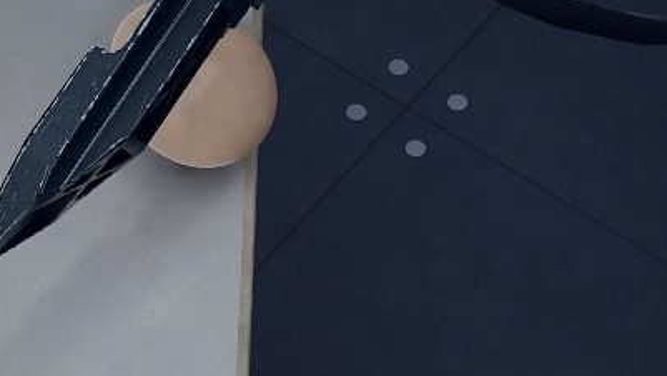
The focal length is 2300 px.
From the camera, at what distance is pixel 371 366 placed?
151.2 centimetres

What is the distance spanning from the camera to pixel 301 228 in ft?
5.166

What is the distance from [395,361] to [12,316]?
3.110 feet

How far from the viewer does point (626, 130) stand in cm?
163.4

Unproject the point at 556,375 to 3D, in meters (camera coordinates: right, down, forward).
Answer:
(0.147, 0.124, 1.513)

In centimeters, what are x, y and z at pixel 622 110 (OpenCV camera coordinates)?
(20.8, -5.6, 164.4)

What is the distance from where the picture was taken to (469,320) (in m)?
1.536

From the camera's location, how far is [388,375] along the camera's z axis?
1509mm

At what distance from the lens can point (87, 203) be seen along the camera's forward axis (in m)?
0.600

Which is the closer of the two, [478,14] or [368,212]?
[368,212]

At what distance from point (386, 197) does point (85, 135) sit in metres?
1.116

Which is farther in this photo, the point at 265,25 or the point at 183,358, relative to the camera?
the point at 265,25

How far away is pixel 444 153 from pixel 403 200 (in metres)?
0.051

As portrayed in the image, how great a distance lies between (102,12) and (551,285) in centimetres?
94.9

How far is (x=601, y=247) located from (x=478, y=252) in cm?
8.5

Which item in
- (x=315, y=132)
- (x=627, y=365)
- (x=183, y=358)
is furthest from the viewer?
(x=315, y=132)

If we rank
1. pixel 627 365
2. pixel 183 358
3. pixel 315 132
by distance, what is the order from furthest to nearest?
pixel 315 132, pixel 627 365, pixel 183 358

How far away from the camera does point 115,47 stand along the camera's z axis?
1.954 ft

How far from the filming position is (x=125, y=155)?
493 mm

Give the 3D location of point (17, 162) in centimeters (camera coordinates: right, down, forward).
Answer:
(-6.6, -0.5, 47.8)

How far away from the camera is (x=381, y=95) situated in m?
1.644

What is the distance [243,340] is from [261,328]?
37.35 inches

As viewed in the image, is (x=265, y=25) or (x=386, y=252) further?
(x=265, y=25)
